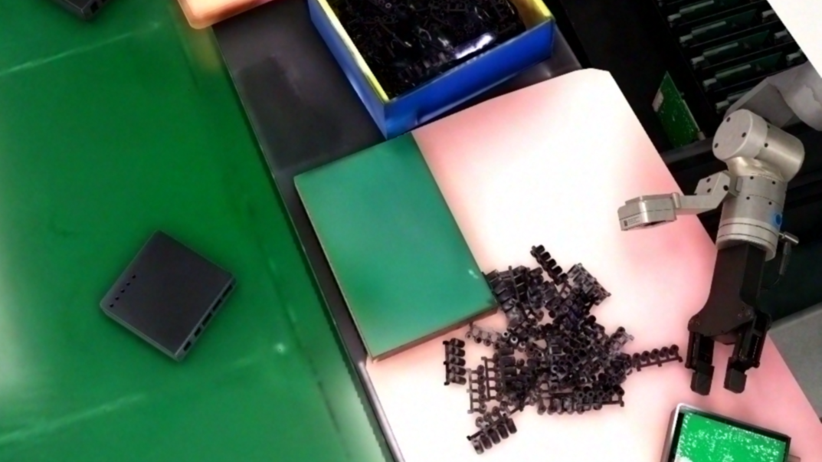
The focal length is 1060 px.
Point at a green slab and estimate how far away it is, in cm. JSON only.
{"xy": [354, 217], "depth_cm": 116.1}
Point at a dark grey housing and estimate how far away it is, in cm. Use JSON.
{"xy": [167, 320], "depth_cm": 117.0}
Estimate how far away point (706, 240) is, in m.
1.151
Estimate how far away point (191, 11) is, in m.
1.297
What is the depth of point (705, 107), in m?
1.486
